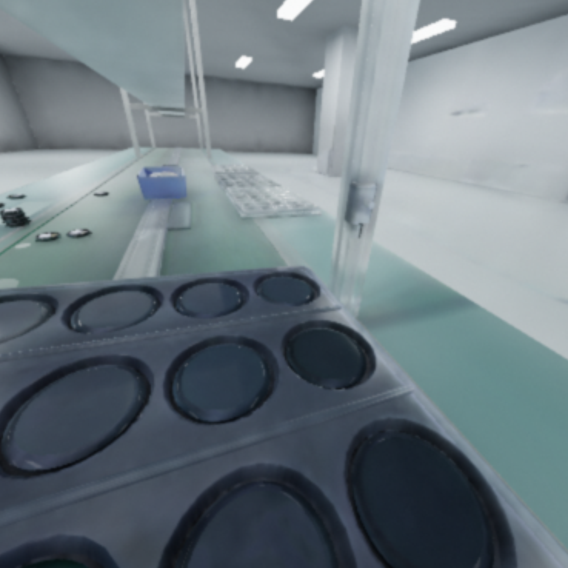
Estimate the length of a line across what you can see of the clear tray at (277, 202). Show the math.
True span: about 27.6 cm
Edge pixels: (232, 204), (309, 201)
Apparent span = sqrt((309 - 232)^2 + (204 - 201)^2) = 77 px
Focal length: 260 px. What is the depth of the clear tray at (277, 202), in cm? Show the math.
Depth = focal length * true span / apparent span = 260 * 27.6 / 77 = 93.2 cm
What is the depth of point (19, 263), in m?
0.502
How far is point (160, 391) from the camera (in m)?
0.109
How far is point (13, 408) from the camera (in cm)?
10.0
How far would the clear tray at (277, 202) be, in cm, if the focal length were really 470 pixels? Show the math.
Depth = focal length * true span / apparent span = 470 * 27.6 / 77 = 168.5 cm
